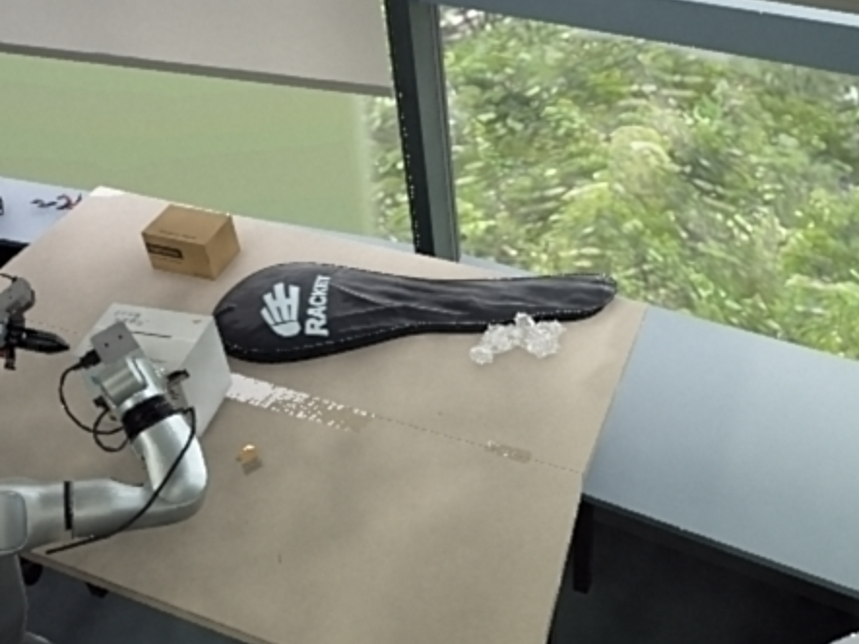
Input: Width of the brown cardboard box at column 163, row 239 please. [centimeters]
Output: 12 centimeters
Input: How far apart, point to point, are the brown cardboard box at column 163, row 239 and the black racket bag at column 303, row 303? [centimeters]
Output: 30 centimeters
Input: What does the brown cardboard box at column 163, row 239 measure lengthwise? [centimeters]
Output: 18 centimeters
